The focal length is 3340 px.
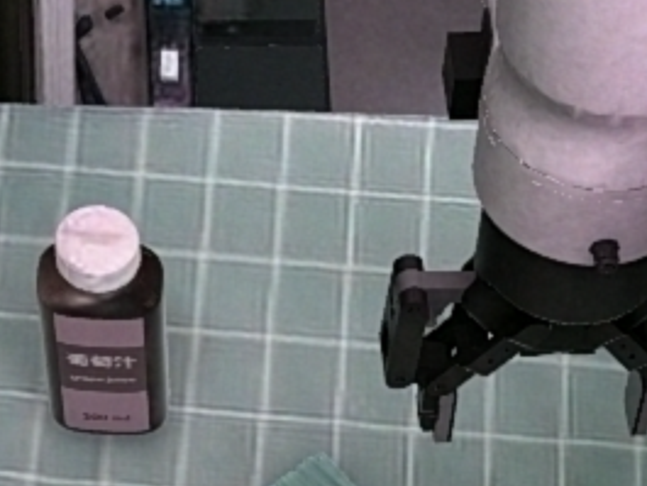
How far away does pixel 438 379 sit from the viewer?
1.38 metres

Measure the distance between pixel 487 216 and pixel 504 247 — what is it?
0.02 metres

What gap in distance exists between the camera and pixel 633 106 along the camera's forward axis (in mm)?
1199

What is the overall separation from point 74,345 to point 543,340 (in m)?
0.34

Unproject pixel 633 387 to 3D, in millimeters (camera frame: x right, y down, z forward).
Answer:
(131, 61, 1416)

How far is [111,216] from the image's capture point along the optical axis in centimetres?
159.3

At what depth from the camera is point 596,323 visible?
1.34 meters

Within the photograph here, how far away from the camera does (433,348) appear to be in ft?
4.55

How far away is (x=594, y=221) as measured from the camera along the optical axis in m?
1.25

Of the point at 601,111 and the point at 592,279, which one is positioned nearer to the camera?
the point at 601,111

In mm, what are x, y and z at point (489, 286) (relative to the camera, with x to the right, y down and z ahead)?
(66, 18, 1334)

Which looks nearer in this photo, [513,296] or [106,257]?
[513,296]

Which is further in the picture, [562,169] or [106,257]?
[106,257]

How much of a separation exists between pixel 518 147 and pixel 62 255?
394 millimetres

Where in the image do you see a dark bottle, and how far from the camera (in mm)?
(101, 394), 1667 mm

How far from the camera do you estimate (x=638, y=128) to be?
1214 millimetres

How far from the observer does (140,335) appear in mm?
1621

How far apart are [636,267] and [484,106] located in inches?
3.60
